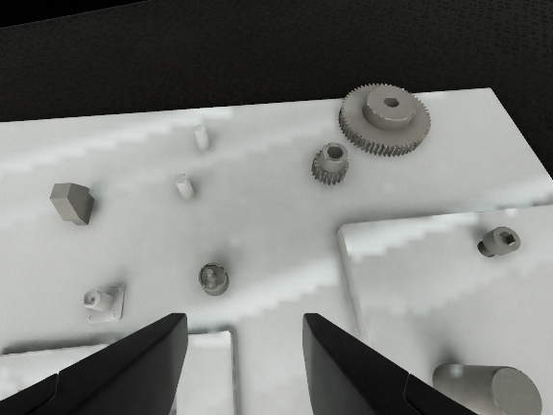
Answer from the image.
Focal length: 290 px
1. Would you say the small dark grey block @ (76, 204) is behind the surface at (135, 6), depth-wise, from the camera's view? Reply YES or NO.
NO
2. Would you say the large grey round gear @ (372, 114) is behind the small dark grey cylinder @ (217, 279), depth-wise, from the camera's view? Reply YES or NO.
YES
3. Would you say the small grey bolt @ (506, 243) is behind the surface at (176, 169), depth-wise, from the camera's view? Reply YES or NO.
NO
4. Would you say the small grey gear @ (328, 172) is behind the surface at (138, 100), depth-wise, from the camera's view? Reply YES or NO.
NO
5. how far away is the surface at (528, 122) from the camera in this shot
Looks like 23.4 centimeters.
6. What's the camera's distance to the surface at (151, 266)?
16.0 centimeters, roughly.
